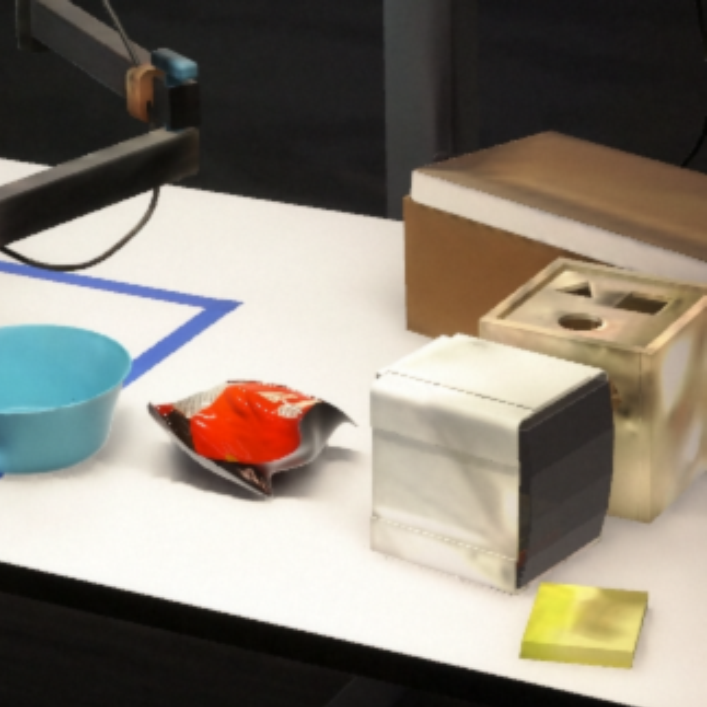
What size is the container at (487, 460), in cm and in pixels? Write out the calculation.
Physical span ~ 17.9 cm
Edges: (372, 435), (610, 495)
Apparent span = sqrt((610 - 372)**2 + (495 - 435)**2) = 245 px
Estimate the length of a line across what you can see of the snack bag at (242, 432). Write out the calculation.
Physical span ~ 8.0 cm
Edges: (222, 474), (267, 383)
Apparent span = sqrt((267 - 222)**2 + (474 - 383)**2) = 102 px
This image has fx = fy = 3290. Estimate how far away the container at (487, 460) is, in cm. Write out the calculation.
Distance from the camera = focal length * physical span / apparent span = 3290 * 17.9 / 245 = 240.4 cm
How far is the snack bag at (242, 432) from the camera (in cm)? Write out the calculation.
Distance from the camera = focal length * physical span / apparent span = 3290 * 8.0 / 102 = 258.0 cm
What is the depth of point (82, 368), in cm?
268.0
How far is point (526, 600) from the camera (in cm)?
235.2
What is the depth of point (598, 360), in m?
2.419
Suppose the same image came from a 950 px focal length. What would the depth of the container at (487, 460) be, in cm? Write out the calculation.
Distance from the camera = focal length * physical span / apparent span = 950 * 17.9 / 245 = 69.4 cm
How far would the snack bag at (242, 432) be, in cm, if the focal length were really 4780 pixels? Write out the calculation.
Distance from the camera = focal length * physical span / apparent span = 4780 * 8.0 / 102 = 374.9 cm
